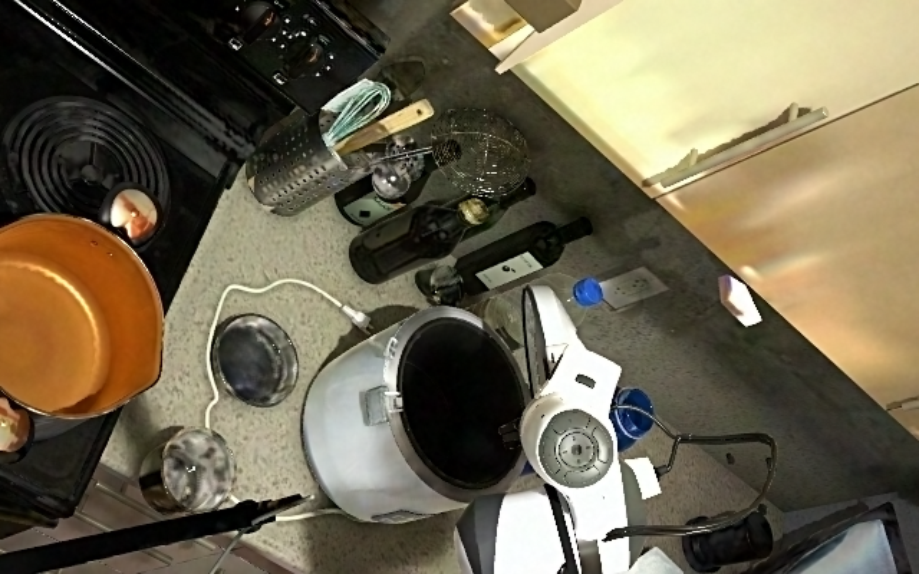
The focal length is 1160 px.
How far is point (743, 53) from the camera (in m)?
1.14
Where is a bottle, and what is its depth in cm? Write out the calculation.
Position in the image: (417, 243)
Endpoints: (397, 215), (419, 268)
Size in pixels = sqrt((419 - 397)^2 + (268 - 215)^2) = 57 px
Real size: about 8.5 cm
Distance from the camera = focal length * real size / size in pixels = 1160 * 8.5 / 57 = 173.0 cm
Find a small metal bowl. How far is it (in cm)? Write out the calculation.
Position in the image: (190, 481)
Endpoints: (139, 470), (236, 470)
Size in pixels = 236 - 139 = 97 px
Real size: about 11.7 cm
Distance from the camera = focal length * real size / size in pixels = 1160 * 11.7 / 97 = 139.9 cm
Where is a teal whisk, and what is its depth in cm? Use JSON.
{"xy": [329, 137], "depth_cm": 163.6}
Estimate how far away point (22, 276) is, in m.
1.35
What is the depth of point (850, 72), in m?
1.12
